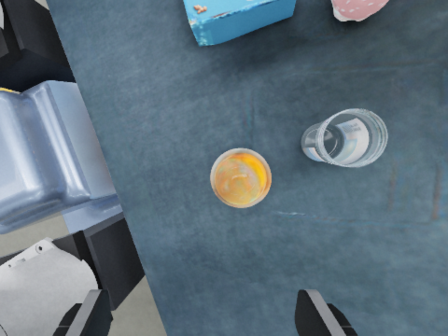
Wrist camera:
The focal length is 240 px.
In the plane perpendicular to the gripper's axis, the tool must move to align with the surface at (x=245, y=73) by three inches to the right and five inches up.
To be level with the clear jar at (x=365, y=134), the gripper must still advance seven inches.
Seen from the camera, the orange jelly lies at a depth of thirteen inches.
The gap between the jaw tips and the surface at (x=125, y=59) is about fifteen inches.
Looking down the gripper's axis, the fingertips are behind the surface at (x=233, y=198) by eight inches.
The image puts the surface at (x=245, y=73) at a depth of fourteen inches.
Lining my fingers up with the clear jar takes a sideways move of seven inches to the right.
